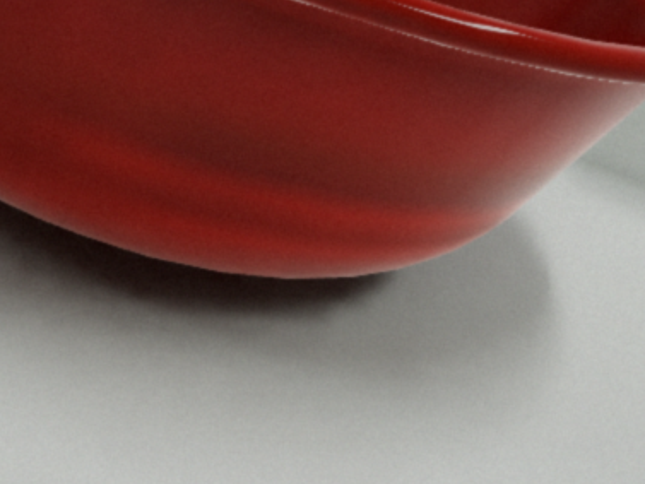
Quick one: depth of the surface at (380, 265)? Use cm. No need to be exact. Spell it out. eighteen centimetres
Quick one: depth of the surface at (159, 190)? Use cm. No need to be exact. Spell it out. fifteen centimetres
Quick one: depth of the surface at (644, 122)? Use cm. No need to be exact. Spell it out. twenty-eight centimetres
